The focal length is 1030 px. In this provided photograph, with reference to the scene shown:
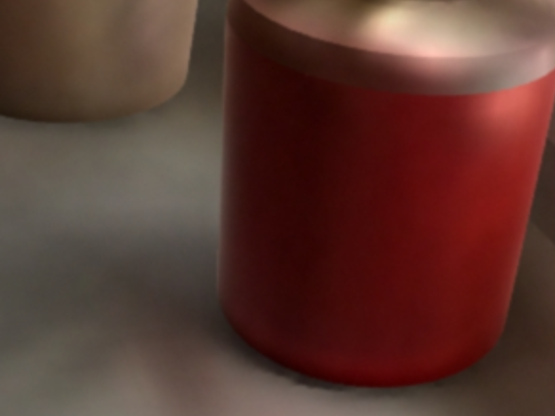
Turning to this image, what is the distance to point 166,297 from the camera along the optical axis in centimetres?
17.7

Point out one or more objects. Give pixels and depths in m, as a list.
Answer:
- small red jar [375,244]: 0.143 m

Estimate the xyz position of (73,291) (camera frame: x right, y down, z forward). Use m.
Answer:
(-0.034, 0.014, 0.177)

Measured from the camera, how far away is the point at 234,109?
0.488 feet

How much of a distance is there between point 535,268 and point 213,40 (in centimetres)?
11.7

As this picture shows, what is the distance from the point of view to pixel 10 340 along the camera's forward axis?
0.542 feet

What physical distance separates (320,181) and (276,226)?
0.039 feet

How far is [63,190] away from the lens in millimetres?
204

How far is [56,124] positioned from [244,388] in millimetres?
93

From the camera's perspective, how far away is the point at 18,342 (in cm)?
16.5

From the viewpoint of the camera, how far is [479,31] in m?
0.13

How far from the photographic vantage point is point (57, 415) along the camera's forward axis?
15.2 cm

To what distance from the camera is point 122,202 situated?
0.662 ft

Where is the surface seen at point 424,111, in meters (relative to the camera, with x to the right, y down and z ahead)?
(0.019, -0.013, 0.132)
